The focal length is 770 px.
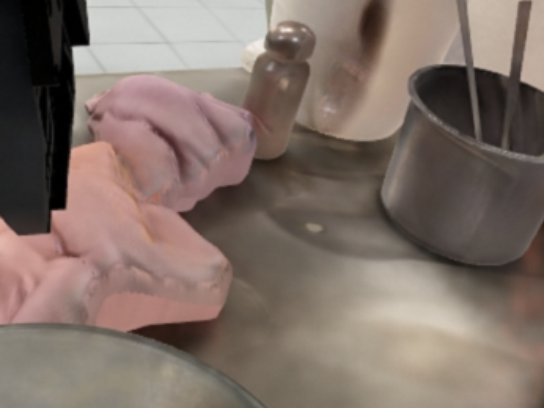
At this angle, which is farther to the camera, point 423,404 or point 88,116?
point 88,116

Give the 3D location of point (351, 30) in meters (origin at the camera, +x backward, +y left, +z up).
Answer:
(-0.519, -0.054, 0.118)

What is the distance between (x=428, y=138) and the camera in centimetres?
46.3

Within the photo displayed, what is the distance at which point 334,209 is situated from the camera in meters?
0.51

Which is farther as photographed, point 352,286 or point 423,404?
point 352,286

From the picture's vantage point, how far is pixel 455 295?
1.514ft

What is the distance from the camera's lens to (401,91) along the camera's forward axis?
0.55 m

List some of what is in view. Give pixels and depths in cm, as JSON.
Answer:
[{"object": "small shaker", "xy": [268, 80], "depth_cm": 50.3}]

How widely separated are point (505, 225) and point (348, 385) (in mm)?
155

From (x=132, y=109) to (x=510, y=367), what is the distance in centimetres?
26.6

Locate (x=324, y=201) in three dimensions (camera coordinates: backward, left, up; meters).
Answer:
(-0.513, -0.035, 0.002)

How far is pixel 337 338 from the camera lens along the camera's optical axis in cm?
40.9

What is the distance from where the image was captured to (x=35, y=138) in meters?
0.23

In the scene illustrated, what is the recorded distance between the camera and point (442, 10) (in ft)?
1.69

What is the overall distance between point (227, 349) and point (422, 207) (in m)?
0.17

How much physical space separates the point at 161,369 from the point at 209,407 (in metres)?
0.02

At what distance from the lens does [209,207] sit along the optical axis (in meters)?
0.48
